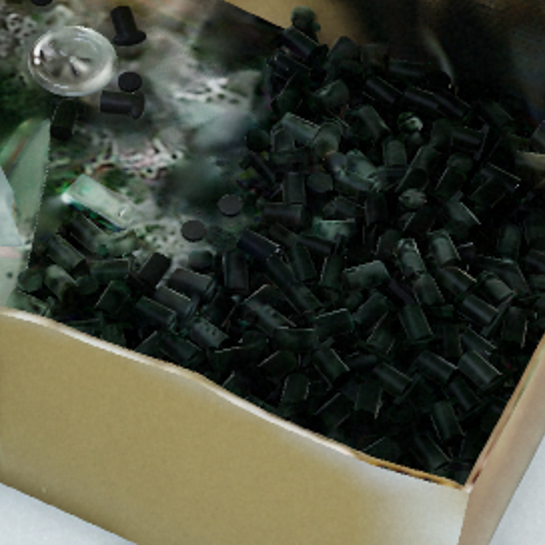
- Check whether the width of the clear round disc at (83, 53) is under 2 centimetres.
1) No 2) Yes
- 1
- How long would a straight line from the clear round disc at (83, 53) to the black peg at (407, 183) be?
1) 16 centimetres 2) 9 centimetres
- 1
